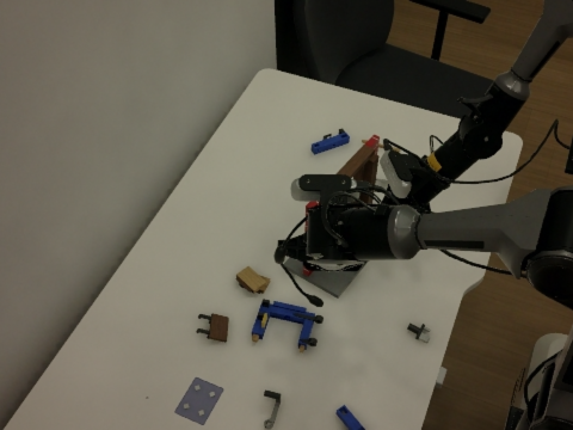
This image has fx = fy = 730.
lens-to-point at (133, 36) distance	117.1 centimetres
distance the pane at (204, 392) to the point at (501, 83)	64.6 centimetres
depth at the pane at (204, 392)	111.8 centimetres
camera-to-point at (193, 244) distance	132.1 centimetres
